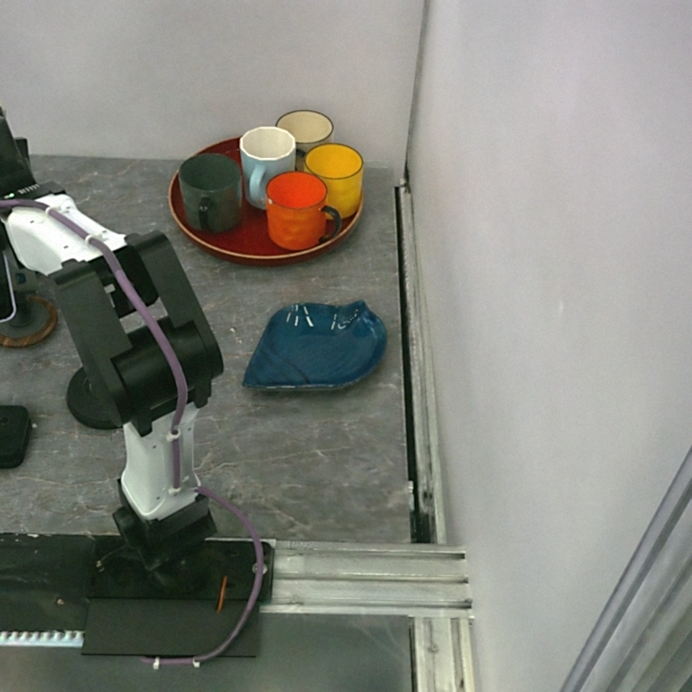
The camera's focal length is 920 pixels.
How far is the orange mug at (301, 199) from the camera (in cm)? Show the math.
Real size ≈ 11.5 cm
Edge pixels: (299, 171), (307, 248)
Size in pixels = √((307 − 299)² + (248 − 171)²) = 77 px
Depth = focal length × real size ÷ size in pixels = 920 × 11.5 ÷ 77 = 137.4 cm
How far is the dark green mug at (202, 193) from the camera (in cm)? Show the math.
Real size ≈ 8.9 cm
Edge pixels: (181, 193), (241, 193)
Size in pixels = 241 − 181 = 60 px
Depth = focal length × real size ÷ size in pixels = 920 × 8.9 ÷ 60 = 136.5 cm
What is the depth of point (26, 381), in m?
1.184
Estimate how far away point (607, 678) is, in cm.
58.7
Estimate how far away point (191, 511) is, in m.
0.907
